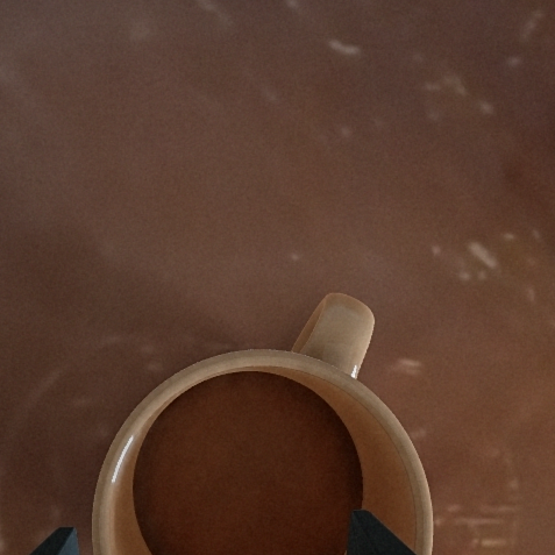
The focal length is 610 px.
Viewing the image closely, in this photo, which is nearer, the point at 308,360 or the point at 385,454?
the point at 308,360

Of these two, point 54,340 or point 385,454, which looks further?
point 54,340

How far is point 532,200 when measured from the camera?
0.921 feet

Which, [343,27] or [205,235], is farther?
[343,27]

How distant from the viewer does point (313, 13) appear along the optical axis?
29.3cm

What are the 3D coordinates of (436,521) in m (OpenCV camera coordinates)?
(0.064, 0.098, 0.244)

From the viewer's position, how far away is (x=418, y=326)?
0.26 metres

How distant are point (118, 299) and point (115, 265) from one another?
0.048 feet

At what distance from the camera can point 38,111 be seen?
0.27m

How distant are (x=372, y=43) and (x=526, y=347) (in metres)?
0.15

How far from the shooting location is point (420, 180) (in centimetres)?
27.8

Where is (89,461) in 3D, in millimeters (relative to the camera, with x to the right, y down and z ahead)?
(-76, 74, 237)

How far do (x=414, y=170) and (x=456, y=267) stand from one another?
0.154 feet

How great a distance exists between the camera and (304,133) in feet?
0.92

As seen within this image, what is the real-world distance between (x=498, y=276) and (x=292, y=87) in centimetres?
12.4

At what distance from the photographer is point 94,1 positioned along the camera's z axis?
28.5 centimetres

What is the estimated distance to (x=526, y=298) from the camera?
10.61 inches

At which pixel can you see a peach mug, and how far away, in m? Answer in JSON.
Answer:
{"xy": [294, 445], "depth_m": 0.239}
